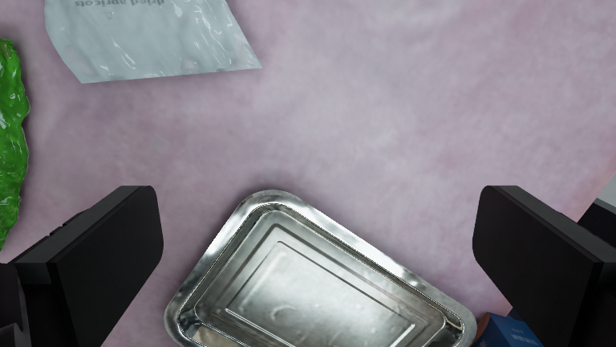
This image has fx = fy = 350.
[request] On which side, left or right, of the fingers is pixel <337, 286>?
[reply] Right
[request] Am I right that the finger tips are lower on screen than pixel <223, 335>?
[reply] Nope
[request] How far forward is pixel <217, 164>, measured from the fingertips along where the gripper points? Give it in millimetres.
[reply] 188 millimetres
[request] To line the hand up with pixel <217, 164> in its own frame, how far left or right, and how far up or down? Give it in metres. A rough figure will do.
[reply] Left: 0.08 metres and down: 0.05 metres
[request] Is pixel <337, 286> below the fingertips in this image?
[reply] Yep
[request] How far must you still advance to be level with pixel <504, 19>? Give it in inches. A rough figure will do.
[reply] 7 inches
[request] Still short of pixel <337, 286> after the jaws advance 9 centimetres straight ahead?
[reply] Yep
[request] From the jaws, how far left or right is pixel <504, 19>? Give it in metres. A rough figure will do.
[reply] Right: 0.14 metres
